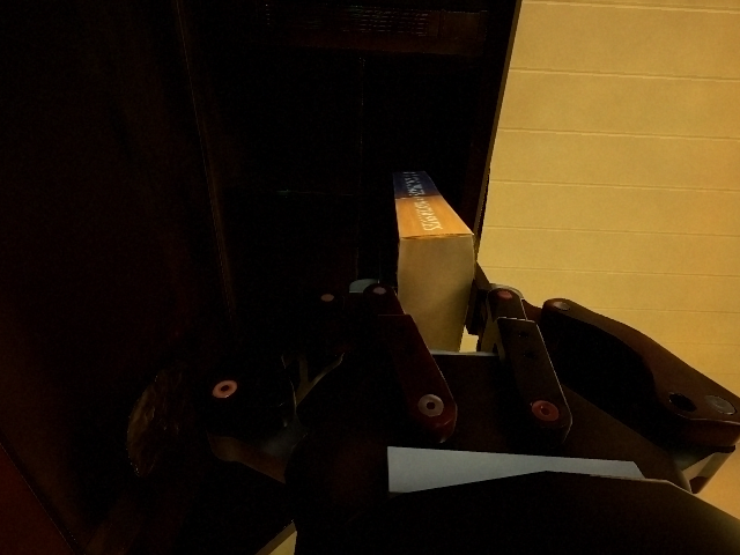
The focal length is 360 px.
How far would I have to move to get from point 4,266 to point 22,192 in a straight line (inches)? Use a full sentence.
Measured in 3D, the distance from point 4,266 to point 22,192 is 1.3 inches.
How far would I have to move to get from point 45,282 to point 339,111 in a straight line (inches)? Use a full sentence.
Measured in 3D, the distance from point 45,282 to point 339,111 is 17.8 inches.
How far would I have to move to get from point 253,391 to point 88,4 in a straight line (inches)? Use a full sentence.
Measured in 3D, the distance from point 253,391 to point 88,4 is 9.0 inches.
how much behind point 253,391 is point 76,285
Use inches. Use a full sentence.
The distance from the camera to point 76,285 exceeds that to point 253,391 by 4.1 inches.
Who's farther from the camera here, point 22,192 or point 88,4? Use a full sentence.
Of the pair point 22,192 and point 88,4, the one farther out is point 88,4.
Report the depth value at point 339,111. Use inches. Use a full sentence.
The estimated depth of point 339,111 from the camera is 21.0 inches.
